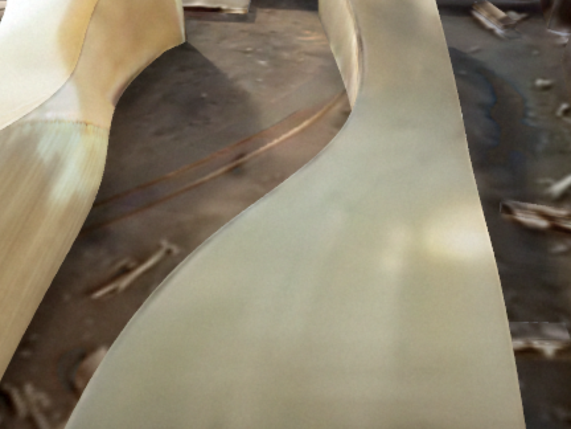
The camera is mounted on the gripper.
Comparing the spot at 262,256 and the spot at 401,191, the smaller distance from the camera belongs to the spot at 262,256.
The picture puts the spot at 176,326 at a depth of 0.078 meters.
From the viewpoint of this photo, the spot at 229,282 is 0.087 meters away.
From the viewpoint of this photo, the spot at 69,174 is 0.169 meters away.
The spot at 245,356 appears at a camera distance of 0.074 meters.
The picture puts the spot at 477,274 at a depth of 0.089 meters.
